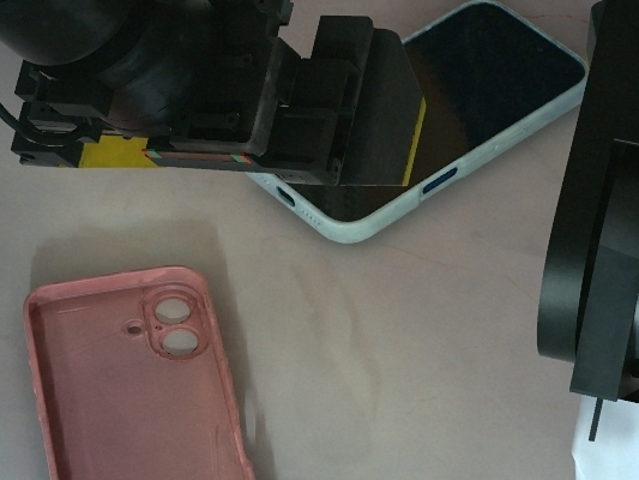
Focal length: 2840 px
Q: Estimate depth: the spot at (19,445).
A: Around 109.3 cm.
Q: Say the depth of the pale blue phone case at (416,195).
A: Around 117.7 cm.
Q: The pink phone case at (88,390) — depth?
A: Around 110.8 cm.
